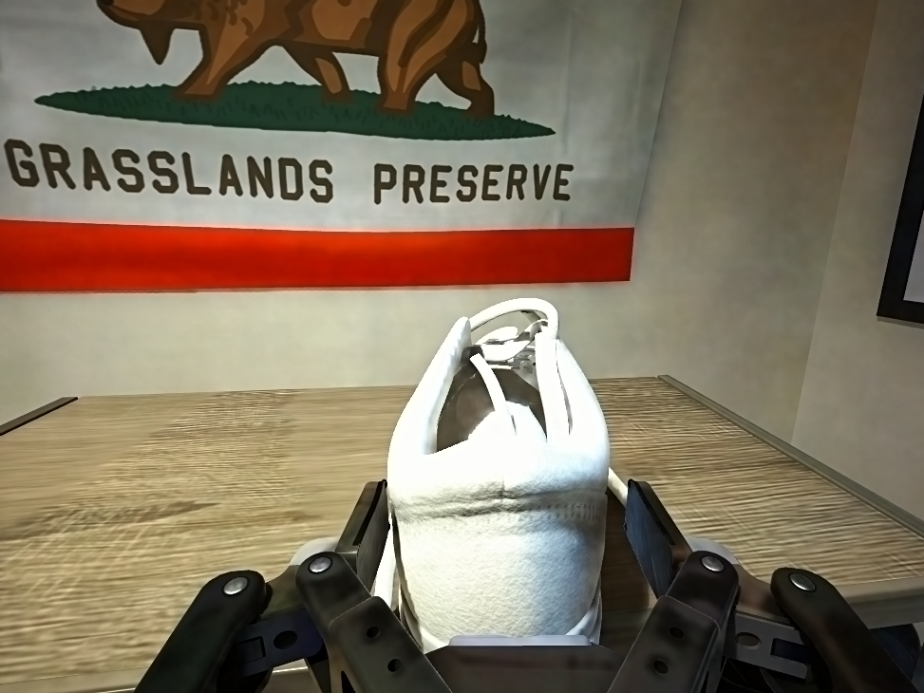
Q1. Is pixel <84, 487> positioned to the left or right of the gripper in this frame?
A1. left

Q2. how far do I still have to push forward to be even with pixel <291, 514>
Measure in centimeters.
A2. 7 cm

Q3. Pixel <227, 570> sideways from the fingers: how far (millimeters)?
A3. 132 mm to the left

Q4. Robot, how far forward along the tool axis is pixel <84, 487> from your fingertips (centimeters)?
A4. 9 cm

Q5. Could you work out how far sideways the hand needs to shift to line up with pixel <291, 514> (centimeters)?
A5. 12 cm to the left

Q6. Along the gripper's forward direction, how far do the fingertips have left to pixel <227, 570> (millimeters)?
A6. 24 mm

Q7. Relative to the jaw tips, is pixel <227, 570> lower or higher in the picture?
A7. lower

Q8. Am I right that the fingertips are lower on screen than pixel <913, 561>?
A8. no

